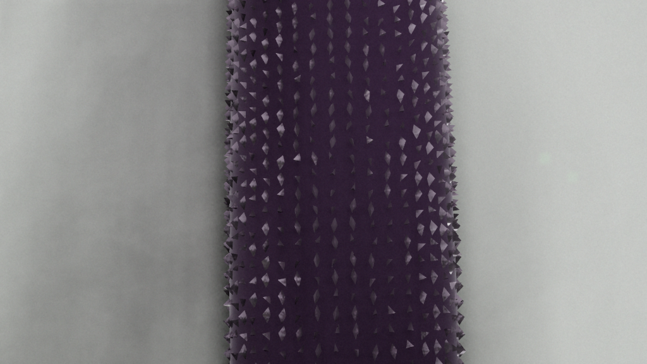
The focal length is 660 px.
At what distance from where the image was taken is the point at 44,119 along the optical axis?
12.6 centimetres

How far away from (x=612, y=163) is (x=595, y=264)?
25 millimetres

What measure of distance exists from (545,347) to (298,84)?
78 mm

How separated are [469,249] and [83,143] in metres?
0.081

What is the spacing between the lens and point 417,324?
92 mm

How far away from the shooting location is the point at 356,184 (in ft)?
0.310

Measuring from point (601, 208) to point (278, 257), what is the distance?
88 mm

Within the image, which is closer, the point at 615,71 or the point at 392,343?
the point at 392,343

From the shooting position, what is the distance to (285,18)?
4.05 inches

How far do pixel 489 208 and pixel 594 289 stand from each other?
2.8 cm

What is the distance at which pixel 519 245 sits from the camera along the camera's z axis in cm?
14.1

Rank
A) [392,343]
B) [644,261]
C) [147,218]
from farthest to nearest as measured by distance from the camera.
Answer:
[644,261]
[147,218]
[392,343]

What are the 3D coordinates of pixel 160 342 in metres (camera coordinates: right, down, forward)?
(-0.029, 0.029, 0.119)

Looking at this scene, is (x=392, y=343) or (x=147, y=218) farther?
(x=147, y=218)

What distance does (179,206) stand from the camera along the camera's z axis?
0.127m

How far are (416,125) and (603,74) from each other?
82 mm

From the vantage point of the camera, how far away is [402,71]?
101 mm

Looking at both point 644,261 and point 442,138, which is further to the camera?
point 644,261

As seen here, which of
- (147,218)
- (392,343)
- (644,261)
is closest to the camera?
(392,343)

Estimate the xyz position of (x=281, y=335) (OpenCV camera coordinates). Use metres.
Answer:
(-0.006, 0.021, 0.091)

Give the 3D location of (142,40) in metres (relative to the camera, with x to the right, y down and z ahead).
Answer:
(-0.037, -0.029, 0.136)

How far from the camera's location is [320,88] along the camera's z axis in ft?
0.322

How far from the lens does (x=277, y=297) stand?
93 mm
